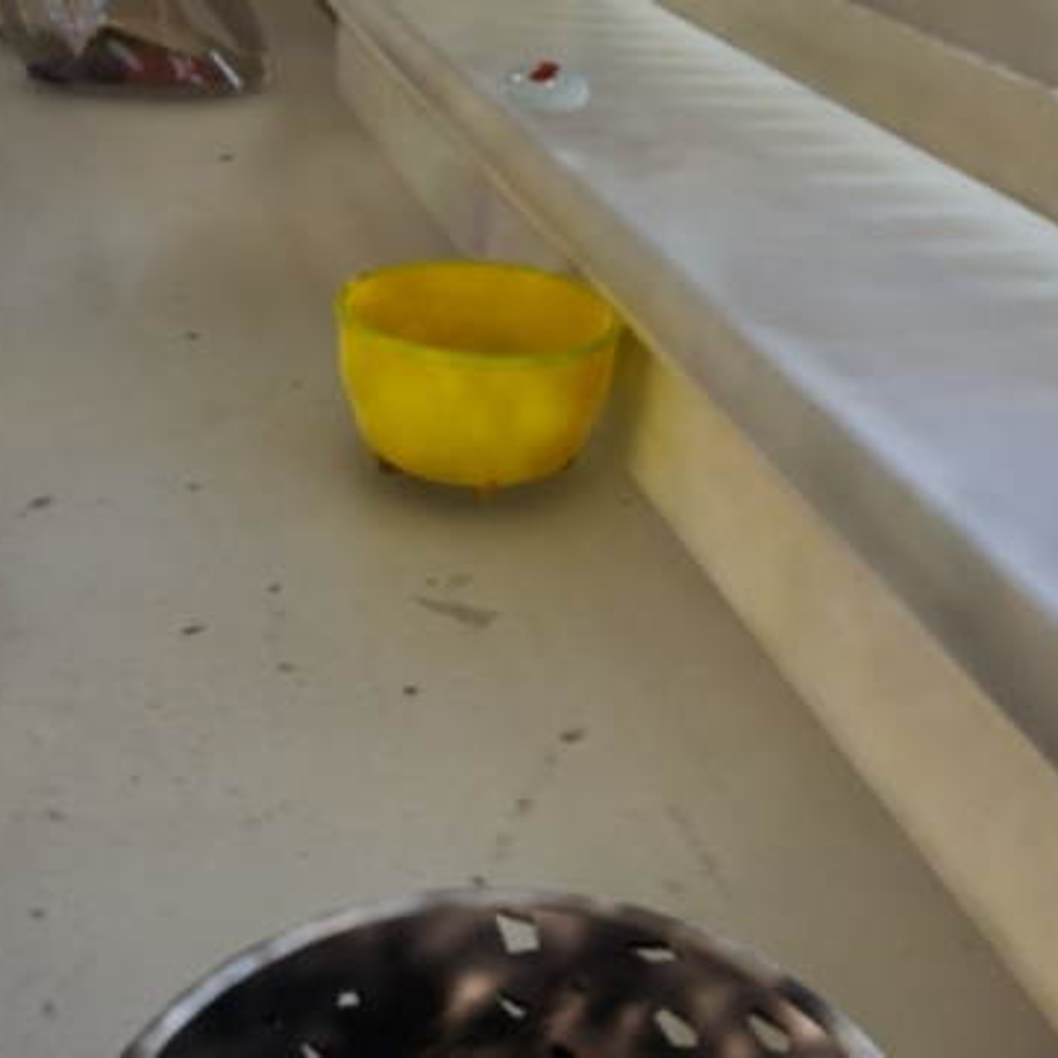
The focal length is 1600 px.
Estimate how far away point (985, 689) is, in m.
0.168
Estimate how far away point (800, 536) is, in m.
0.270
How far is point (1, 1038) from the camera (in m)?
0.191
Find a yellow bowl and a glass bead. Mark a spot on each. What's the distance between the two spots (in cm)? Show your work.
Yellow bowl: pixel (504, 401), depth ≈ 30.9 cm
Glass bead: pixel (530, 80), depth ≈ 32.2 cm
Difference across the image ≈ 6.6 cm
Depth difference = 32.2 − 30.9 = 1.3 cm
Distance = √(difference across the image² + depth difference²) = √(6.6² + 1.3²) = 6.7 cm
